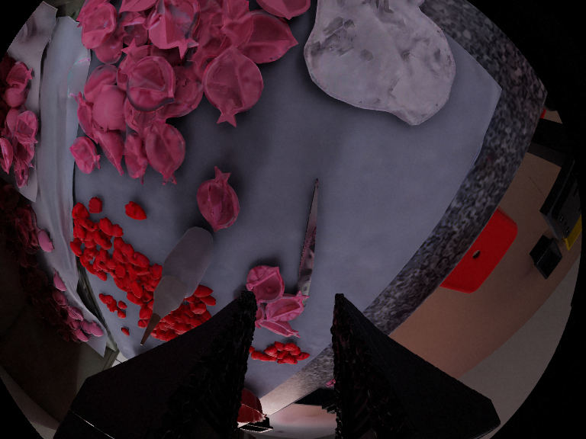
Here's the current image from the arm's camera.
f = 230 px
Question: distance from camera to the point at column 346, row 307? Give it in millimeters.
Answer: 80 millimetres.

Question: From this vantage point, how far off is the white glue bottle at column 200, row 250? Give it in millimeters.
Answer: 142 millimetres from the camera.

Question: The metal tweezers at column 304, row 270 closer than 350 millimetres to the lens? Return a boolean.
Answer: True

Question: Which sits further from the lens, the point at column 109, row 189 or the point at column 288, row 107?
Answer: I'd go with the point at column 109, row 189.

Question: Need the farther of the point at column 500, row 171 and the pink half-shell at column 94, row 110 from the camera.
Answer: The point at column 500, row 171 is more distant.

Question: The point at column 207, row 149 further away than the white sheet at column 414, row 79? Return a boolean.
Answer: True

